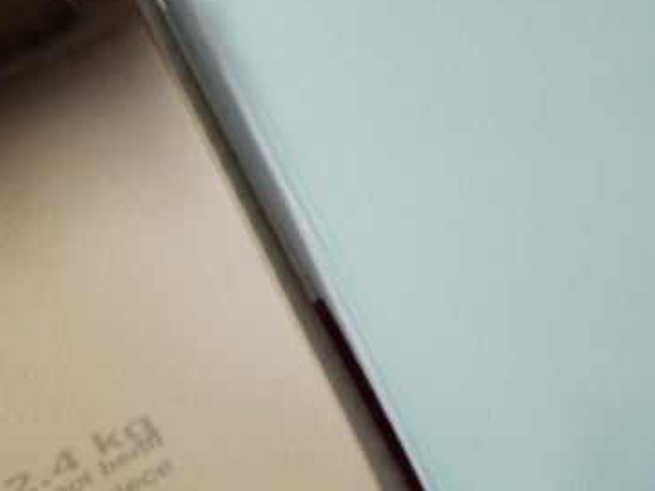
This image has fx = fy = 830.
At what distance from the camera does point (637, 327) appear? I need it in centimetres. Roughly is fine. about 37 centimetres
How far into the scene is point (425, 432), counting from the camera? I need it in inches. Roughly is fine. about 15 inches
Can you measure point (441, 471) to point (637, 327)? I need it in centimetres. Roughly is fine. about 11 centimetres
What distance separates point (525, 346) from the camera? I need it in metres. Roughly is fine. about 0.37 metres
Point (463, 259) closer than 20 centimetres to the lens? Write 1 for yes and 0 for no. 0
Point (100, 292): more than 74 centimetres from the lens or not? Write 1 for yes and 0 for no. 0
